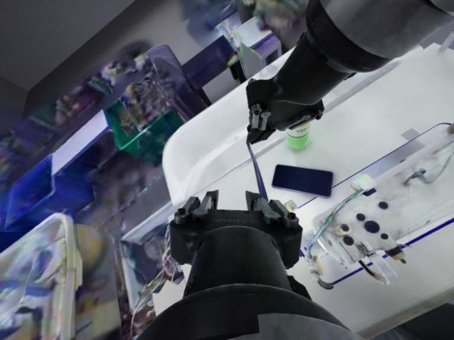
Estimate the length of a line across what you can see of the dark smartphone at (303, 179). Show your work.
Real size ≈ 8.1 cm
Edge pixels: (301, 193), (305, 167)
Size in the image = sqrt((305 - 301)^2 + (193 - 167)^2) = 26 px
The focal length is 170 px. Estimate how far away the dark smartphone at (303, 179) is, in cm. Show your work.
Depth = focal length * real size / size in the image = 170 * 8.1 / 26 = 53.0 cm
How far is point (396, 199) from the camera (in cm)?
24.8
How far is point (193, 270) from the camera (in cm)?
7.5
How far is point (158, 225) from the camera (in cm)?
102.5
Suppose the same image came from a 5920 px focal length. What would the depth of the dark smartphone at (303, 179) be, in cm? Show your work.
Depth = focal length * real size / size in the image = 5920 * 8.1 / 26 = 1844.3 cm
